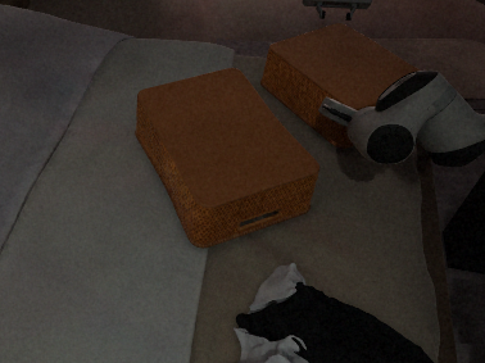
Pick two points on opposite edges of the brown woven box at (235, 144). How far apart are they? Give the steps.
Physical span ≈ 29.5 cm
Edge pixels: (162, 182), (280, 122)
Span in the image = sqrt((280 - 162)^2 + (182 - 122)^2) = 132 px
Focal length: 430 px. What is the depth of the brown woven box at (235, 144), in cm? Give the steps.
Distance from the camera = focal length * physical span / span in the image = 430 * 29.5 / 132 = 96.1 cm
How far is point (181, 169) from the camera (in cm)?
86.2
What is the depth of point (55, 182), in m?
1.044
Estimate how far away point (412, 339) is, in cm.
79.1
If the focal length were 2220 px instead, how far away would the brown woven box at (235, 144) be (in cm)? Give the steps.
Distance from the camera = focal length * physical span / span in the image = 2220 * 29.5 / 132 = 496.1 cm
